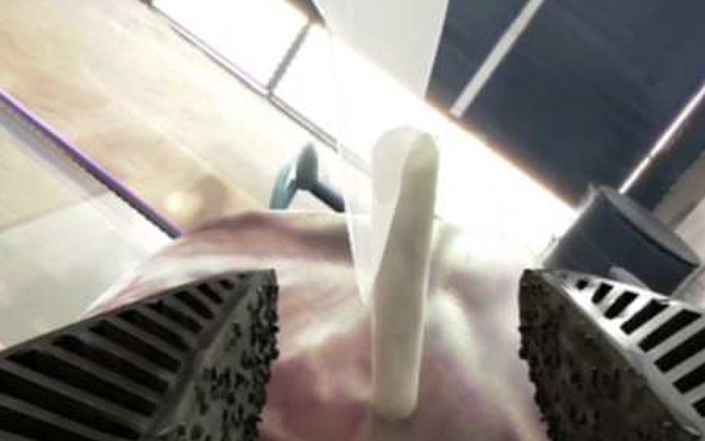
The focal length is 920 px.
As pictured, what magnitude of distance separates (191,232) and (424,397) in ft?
0.221

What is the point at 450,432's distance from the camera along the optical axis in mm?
125

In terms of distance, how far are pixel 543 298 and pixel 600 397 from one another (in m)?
0.015

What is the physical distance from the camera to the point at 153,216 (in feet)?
1.014

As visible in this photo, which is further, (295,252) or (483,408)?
(295,252)

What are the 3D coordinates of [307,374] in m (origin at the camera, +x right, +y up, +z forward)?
(-0.006, -0.022, 0.130)

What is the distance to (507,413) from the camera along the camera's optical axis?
0.132 metres

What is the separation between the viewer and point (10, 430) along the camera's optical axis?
73 mm

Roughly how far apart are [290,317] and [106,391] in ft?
0.213

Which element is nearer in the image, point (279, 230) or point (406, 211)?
point (406, 211)

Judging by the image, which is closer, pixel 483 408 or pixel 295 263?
pixel 483 408

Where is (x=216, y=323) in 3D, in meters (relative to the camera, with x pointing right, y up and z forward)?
(-0.013, -0.010, 0.086)

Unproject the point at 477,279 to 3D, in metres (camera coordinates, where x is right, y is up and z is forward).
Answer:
(0.021, -0.010, 0.154)

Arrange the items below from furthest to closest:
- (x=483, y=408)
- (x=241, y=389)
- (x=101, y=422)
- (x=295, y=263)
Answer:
(x=295, y=263) → (x=483, y=408) → (x=241, y=389) → (x=101, y=422)

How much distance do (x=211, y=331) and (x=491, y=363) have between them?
6.4 centimetres

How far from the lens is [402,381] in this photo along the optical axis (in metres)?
0.114

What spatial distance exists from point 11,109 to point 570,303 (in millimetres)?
265

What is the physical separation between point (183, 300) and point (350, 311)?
0.051 m

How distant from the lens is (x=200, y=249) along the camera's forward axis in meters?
0.162

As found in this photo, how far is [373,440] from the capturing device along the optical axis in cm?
12.1

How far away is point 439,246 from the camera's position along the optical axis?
16.3 centimetres

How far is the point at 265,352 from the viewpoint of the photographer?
0.328 ft

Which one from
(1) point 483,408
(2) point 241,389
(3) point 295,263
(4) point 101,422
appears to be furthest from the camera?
(3) point 295,263
